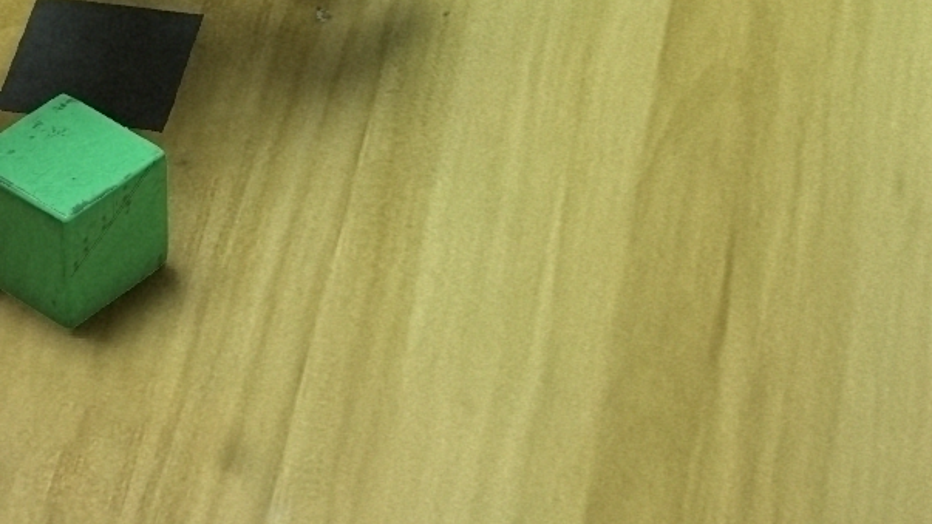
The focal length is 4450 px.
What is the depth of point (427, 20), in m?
1.331
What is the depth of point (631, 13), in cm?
133.8
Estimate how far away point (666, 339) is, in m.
1.222
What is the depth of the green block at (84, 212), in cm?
122.5
